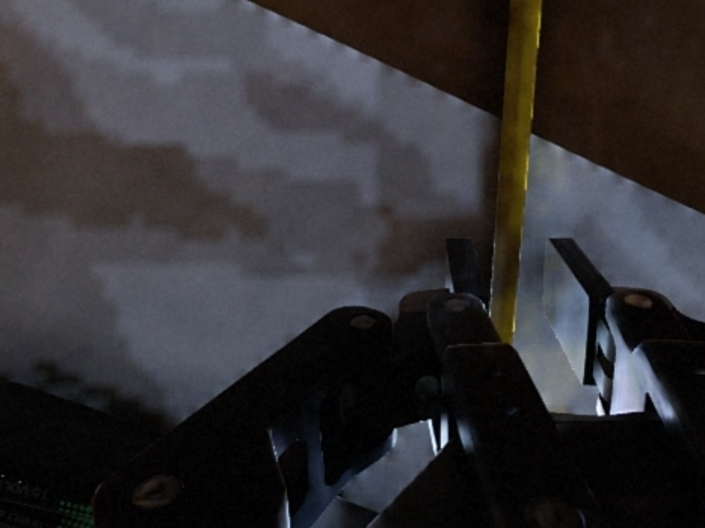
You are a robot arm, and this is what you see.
Of the surface at <533, 254> and the surface at <225, 273>, the one the claw is nearest to is the surface at <533, 254>.
Aligning the claw with the surface at <230, 230> in the end effector's frame takes 78 millimetres left and 7 millimetres up.
The gripper's remaining advance to be level with the surface at <230, 230> is 13 millimetres.
